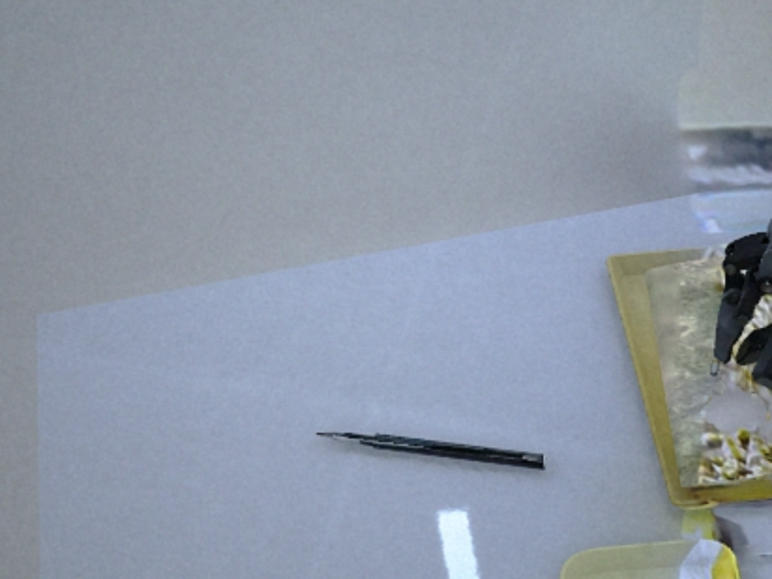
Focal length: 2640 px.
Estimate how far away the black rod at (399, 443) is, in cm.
168.3
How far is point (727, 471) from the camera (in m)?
1.659
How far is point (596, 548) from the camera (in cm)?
159.8
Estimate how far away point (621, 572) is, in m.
1.597
